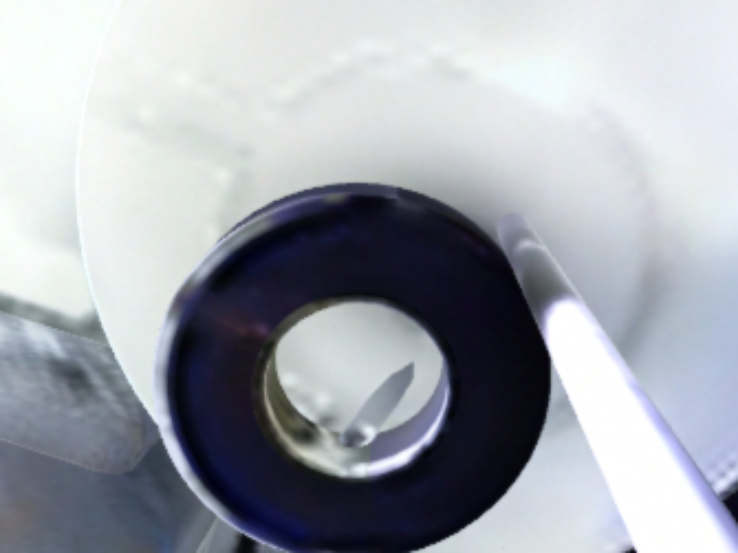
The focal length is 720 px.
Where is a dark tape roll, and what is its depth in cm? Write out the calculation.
Pixel: (245, 426)
Endpoints: (271, 203), (422, 548)
Size in the image = sqrt((422 - 271)**2 + (548 - 203)**2) = 377 px
Real size ~ 8.6 cm
Distance from the camera = focal length * real size / size in the image = 720 * 8.6 / 377 = 16.4 cm
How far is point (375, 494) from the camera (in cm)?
16.3
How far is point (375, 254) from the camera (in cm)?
15.1
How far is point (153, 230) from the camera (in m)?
0.163
